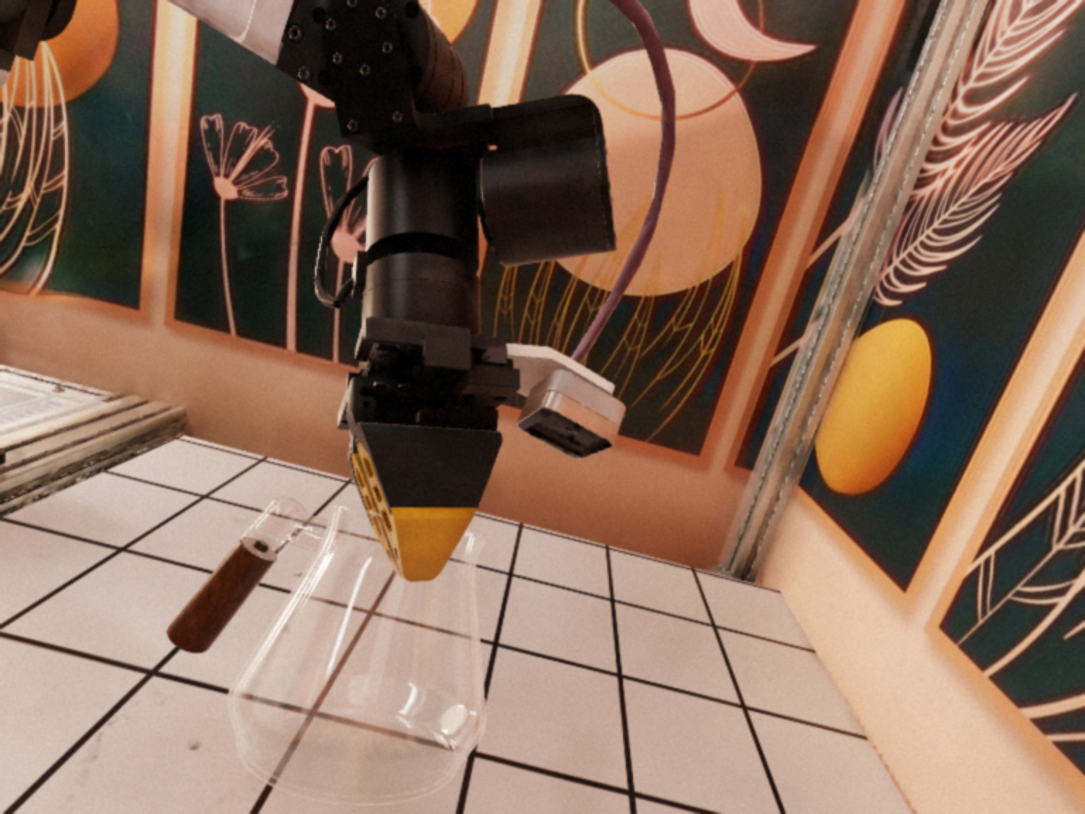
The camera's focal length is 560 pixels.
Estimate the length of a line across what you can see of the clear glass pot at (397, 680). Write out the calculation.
True size ≈ 15.7 cm
Opposite edges: (167, 628), (483, 675)
Size in the image = √((483 - 167)² + (675 - 628)²) = 319 px
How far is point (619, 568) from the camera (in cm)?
59.1
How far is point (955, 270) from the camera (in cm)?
47.7
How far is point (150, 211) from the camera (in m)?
0.645
